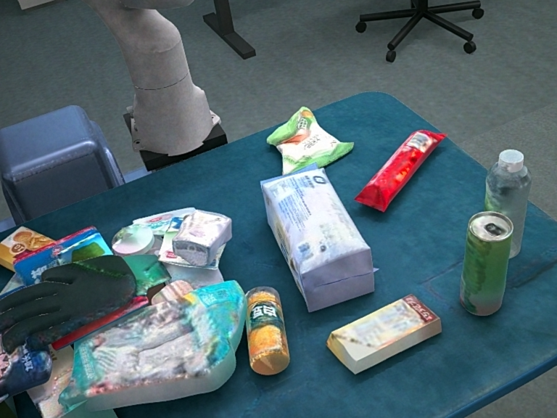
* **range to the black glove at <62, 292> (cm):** 84
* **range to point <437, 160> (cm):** 113
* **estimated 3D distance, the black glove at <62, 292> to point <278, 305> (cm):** 29
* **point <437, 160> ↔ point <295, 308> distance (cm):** 41
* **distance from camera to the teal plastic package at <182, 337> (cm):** 82
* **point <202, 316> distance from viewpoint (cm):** 83
